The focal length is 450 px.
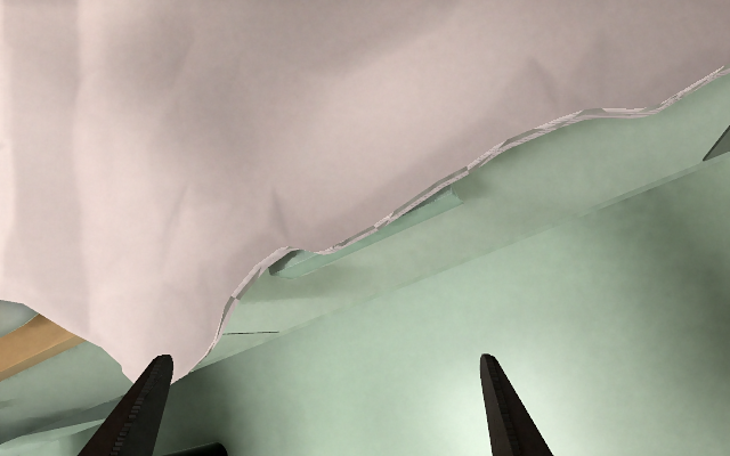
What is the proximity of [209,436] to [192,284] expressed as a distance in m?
0.79

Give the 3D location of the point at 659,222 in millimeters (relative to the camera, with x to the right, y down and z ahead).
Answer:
(429, -7, 662)

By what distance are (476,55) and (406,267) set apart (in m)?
0.29

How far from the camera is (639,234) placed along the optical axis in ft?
2.20

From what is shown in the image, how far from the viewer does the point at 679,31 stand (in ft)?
0.61

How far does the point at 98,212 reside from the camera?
0.31m

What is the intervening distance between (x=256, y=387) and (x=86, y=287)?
2.161 feet

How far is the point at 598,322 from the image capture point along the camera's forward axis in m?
0.67

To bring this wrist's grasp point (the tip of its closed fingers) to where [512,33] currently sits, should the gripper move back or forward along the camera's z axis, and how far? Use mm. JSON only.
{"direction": "forward", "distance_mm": 84}

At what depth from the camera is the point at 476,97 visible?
0.21 metres

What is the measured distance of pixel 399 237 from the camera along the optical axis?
370 millimetres

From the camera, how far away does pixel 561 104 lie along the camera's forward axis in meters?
0.20

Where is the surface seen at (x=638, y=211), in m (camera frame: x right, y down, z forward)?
(0.406, -0.025, 0.676)

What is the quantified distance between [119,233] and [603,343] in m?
0.65

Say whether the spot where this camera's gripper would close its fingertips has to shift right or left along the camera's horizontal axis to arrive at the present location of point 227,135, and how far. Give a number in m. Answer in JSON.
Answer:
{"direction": "left", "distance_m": 0.075}

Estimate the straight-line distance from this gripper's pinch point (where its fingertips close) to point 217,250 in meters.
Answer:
0.15

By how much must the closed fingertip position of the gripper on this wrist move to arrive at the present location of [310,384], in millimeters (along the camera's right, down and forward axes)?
(-91, 261, 720)

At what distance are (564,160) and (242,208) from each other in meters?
0.22

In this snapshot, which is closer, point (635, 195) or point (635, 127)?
point (635, 127)

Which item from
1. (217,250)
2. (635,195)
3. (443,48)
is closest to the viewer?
(443,48)

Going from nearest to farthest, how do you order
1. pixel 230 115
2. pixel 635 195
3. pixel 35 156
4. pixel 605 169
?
pixel 230 115
pixel 35 156
pixel 605 169
pixel 635 195

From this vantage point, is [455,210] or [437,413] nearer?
[455,210]

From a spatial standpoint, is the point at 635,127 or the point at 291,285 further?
the point at 291,285

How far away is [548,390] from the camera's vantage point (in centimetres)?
68.2

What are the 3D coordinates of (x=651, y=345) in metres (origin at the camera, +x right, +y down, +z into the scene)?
(0.403, 0.166, 0.639)

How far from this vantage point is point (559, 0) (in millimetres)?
209

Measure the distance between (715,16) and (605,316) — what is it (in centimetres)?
57.1
